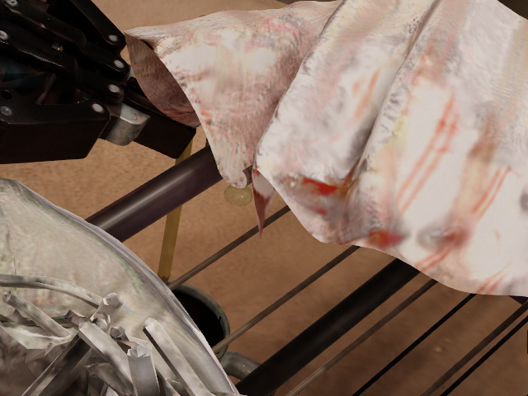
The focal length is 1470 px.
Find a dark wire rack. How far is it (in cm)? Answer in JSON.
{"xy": [306, 346], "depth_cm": 72.3}
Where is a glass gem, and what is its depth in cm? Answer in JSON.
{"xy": [231, 198], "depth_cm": 100.5}
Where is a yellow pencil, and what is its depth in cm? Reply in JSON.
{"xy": [170, 224], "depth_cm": 74.0}
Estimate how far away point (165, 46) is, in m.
0.543
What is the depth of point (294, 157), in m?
0.473
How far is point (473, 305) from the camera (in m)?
0.961
